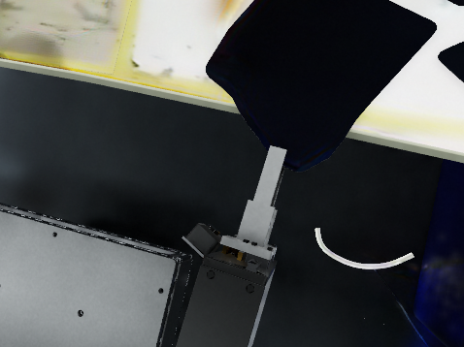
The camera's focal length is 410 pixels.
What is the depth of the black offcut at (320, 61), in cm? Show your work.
Real size ≈ 13.6 cm
Edges: (251, 3), (370, 103)
Size in the image = √((370 - 251)² + (103 - 3)²) = 155 px
Distance = focal length · real size / size in the image = 410 · 13.6 / 155 = 36.0 cm
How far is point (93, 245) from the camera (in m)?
0.783
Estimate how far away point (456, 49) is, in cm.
32.2
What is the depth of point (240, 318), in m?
0.259
